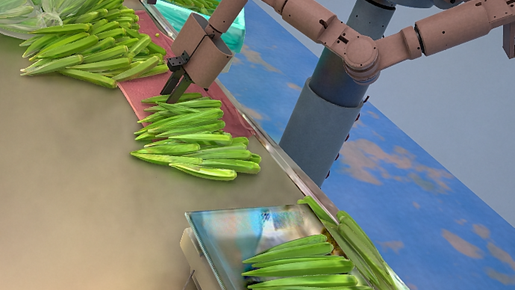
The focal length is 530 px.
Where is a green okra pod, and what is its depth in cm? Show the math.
Pixel: (77, 74)
Edges: (62, 69), (117, 85)
Apparent span = sqrt((117 - 62)^2 + (85 - 69)^2) = 57 px
True span: about 13.0 cm
Distance = focal length * true span / apparent span = 530 * 13.0 / 57 = 120.9 cm
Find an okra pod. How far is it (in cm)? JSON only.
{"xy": [111, 63], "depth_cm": 127.0}
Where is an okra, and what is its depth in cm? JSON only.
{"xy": [311, 260], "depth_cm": 78.3}
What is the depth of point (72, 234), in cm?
86.3
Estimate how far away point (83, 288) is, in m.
0.79
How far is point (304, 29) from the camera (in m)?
1.08
